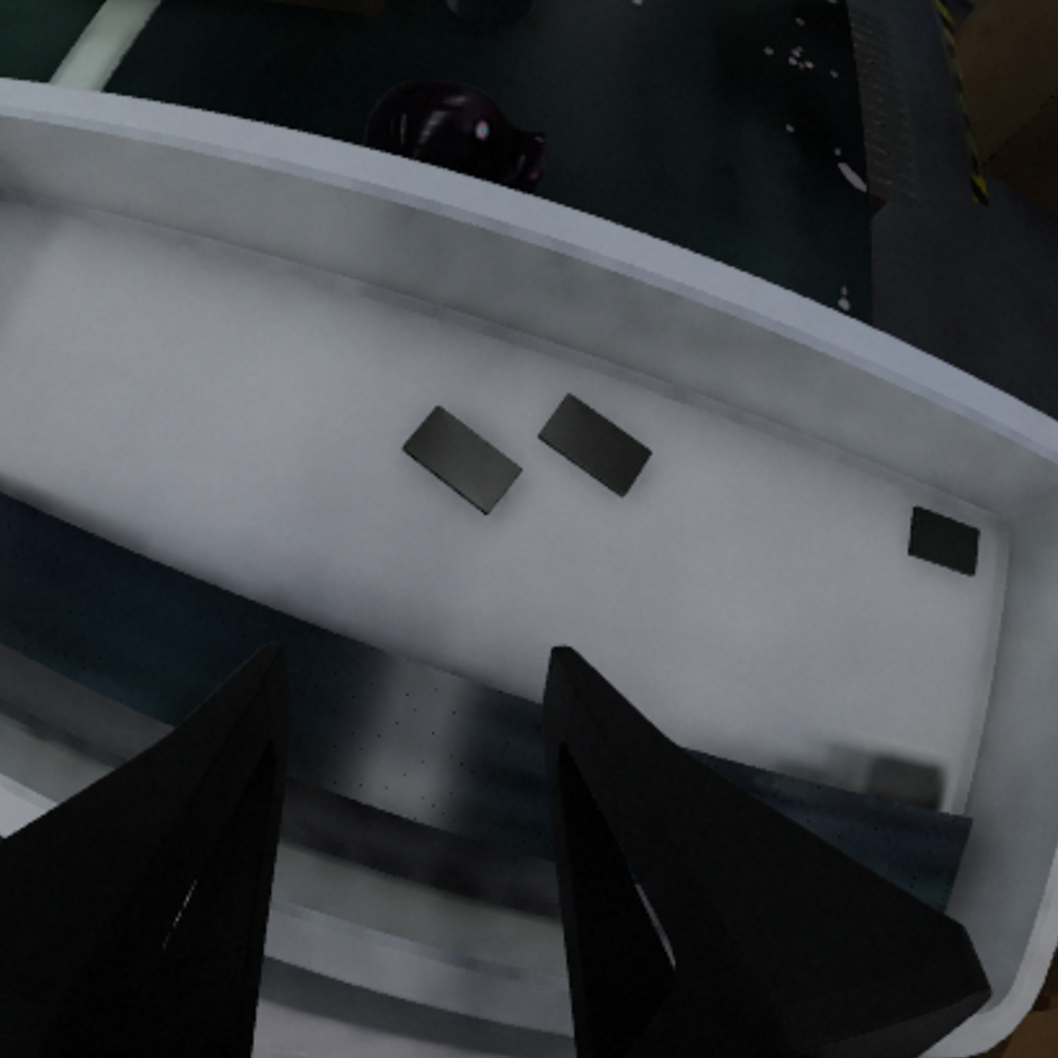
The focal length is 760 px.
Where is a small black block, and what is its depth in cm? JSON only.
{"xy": [578, 433], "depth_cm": 19.7}
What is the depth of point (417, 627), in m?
0.185
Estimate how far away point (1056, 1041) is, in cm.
56.5
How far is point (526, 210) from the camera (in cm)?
16.4
